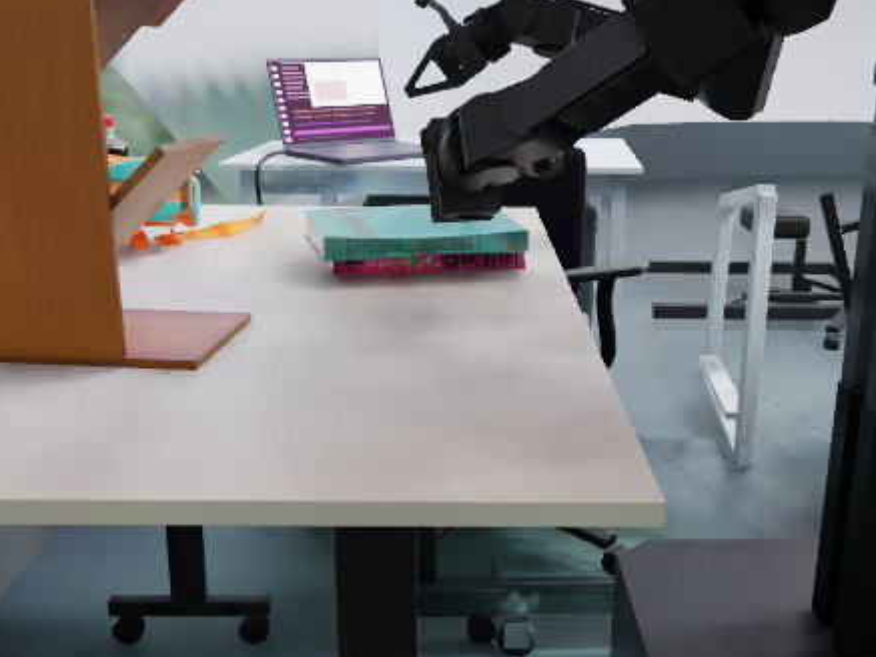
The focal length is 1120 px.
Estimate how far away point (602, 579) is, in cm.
195.6
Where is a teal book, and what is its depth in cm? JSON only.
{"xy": [383, 229], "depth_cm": 133.1}
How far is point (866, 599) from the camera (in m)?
1.47
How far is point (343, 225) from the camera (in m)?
1.34
